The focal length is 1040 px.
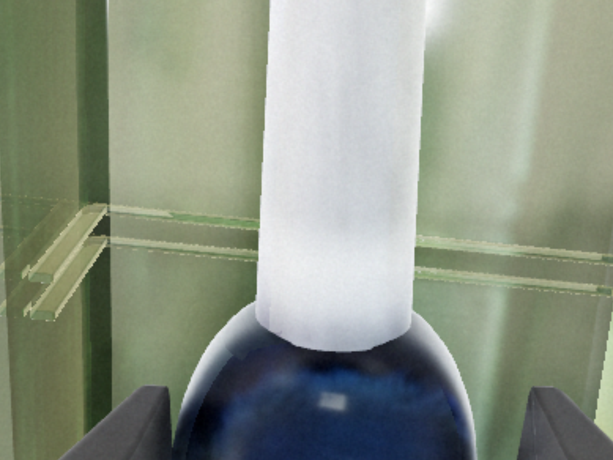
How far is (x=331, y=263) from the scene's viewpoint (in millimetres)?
100

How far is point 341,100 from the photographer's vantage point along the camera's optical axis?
3.76 inches

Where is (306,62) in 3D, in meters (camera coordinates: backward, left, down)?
(-0.096, 0.000, -0.015)

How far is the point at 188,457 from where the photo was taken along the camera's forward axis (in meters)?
0.109

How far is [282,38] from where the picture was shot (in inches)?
3.82

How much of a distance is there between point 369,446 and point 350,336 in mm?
11

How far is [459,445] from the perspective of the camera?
0.107 meters

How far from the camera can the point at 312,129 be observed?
0.318 ft

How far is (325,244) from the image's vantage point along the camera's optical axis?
0.100 meters

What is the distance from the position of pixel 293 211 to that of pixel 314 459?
2.5cm

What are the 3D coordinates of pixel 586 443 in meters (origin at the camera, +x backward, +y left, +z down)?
(-0.093, -0.025, 0.019)

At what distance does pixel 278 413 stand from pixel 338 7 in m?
0.040

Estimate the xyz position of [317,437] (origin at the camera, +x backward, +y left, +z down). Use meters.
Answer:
(-0.104, -0.001, 0.021)

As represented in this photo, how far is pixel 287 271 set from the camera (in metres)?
0.102

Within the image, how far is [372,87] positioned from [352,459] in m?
0.037

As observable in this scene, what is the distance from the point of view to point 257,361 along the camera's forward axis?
104mm

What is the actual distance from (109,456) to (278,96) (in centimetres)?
3.6
